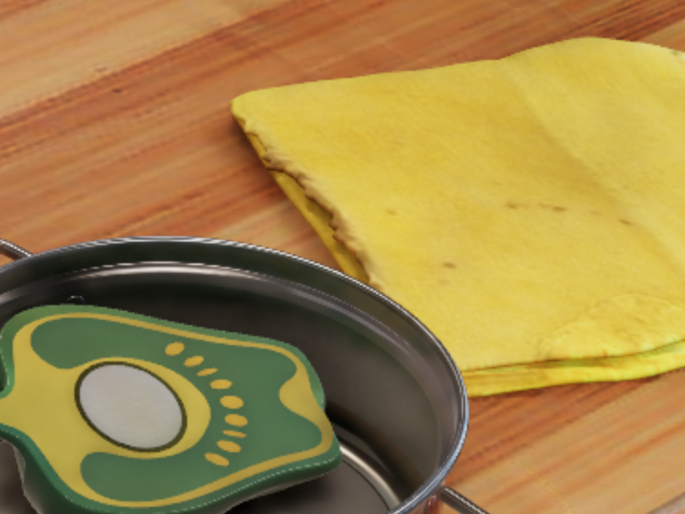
quick check: the green block near (175, 413) or the yellow towel near (549, 191) closer to cam?
(A) the yellow towel (B) the green block
Answer: B
Between pixel (258, 162) and the green block near (175, 413), what's the distance?
(A) 13 cm (B) 26 cm
Answer: A
closest to cam between pixel (77, 351) and pixel (258, 162)?
(A) pixel (258, 162) (B) pixel (77, 351)
Answer: B
For this image, is pixel (138, 360) less than 30 cm away from the camera?
(A) No (B) Yes
Answer: A
how far is the yellow towel near (549, 191) from pixel (77, 351) in real life
(A) 14 cm (B) 9 cm
Answer: A
How far is pixel (293, 28) away from pixel (369, 13)? I need it in centimetres.
Answer: 2 cm
